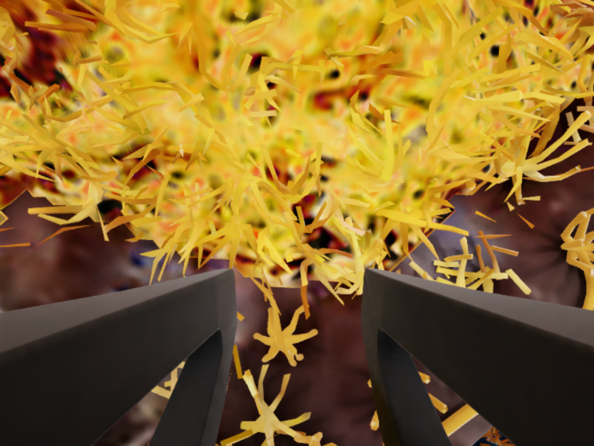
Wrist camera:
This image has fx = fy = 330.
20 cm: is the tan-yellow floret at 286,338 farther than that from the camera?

no

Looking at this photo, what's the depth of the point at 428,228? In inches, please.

3.6 in

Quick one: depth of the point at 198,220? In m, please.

0.105 m

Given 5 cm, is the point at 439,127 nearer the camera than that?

no

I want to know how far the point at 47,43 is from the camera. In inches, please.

4.2 in

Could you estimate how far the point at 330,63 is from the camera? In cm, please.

8.7 cm

